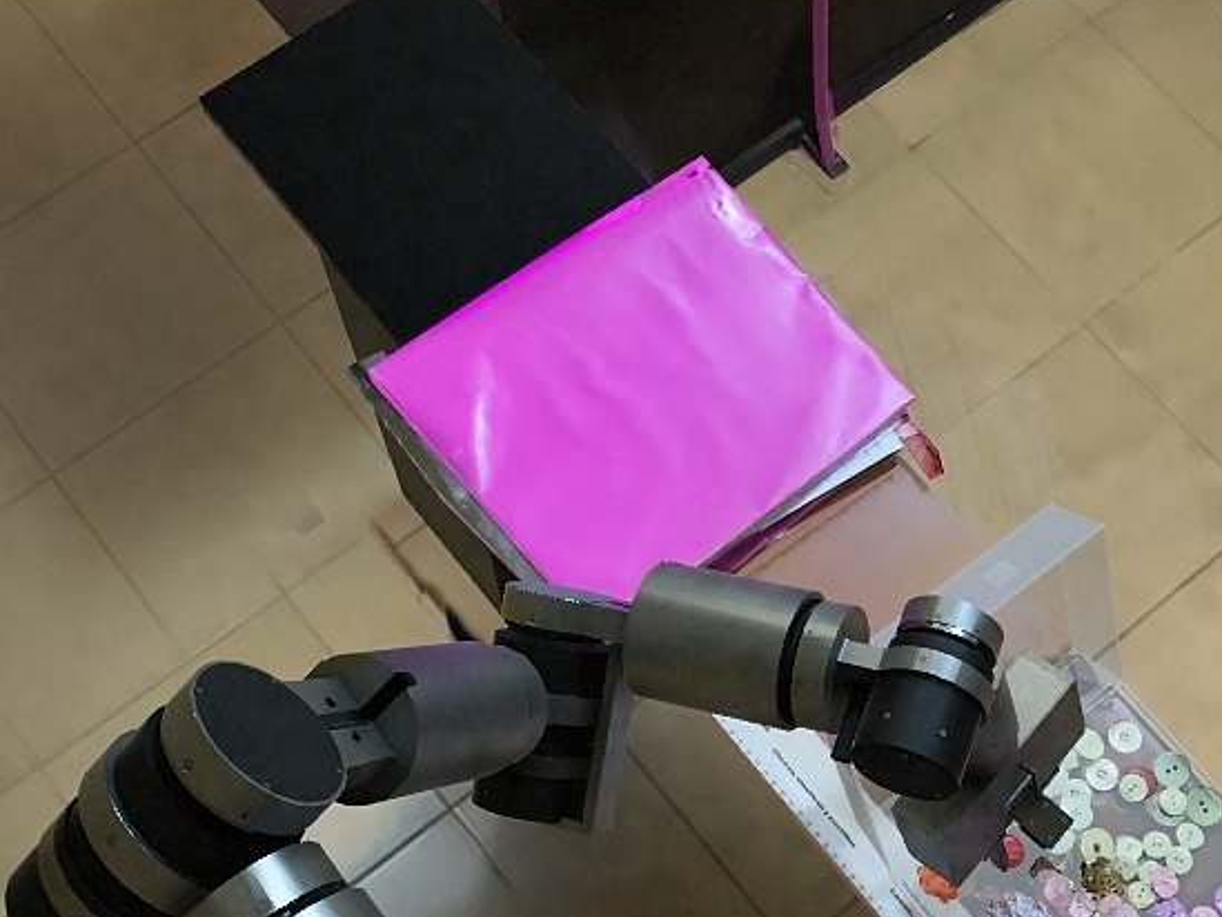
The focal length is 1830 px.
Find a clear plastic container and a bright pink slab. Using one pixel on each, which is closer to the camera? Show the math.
Clear plastic container: pixel (1031, 568), depth ≈ 126.1 cm
Bright pink slab: pixel (582, 377), depth ≈ 143.0 cm
Depths: 126.1 < 143.0
Closer to the camera: clear plastic container
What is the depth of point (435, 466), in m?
1.451
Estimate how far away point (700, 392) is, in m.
1.430
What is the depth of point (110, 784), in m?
0.884
